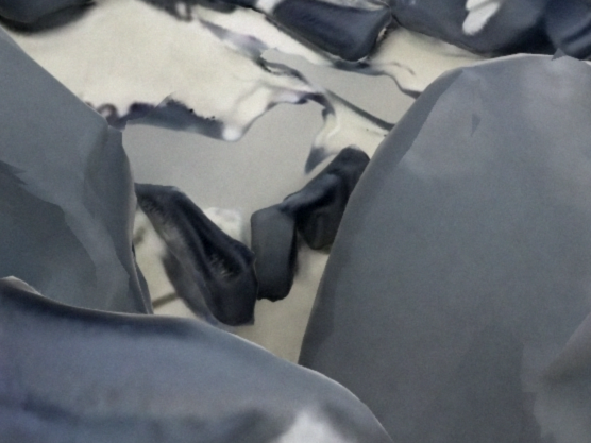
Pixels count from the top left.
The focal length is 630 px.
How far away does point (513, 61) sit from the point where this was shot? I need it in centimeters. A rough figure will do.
32 cm
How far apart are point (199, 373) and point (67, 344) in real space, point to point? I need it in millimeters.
34 mm
